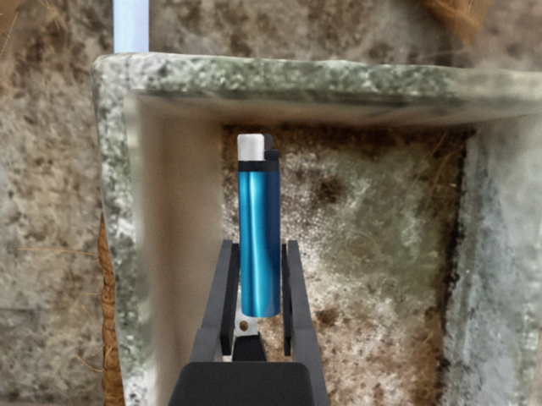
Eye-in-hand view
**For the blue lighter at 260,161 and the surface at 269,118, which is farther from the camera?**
surface at 269,118

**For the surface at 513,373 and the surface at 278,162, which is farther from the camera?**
surface at 513,373

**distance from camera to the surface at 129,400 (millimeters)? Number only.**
169

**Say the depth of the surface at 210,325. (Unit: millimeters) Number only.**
112

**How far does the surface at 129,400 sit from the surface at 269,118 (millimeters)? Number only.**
164

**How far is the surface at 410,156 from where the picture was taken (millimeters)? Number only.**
202

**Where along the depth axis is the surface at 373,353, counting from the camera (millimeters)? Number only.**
227

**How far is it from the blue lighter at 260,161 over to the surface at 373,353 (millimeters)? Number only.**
167

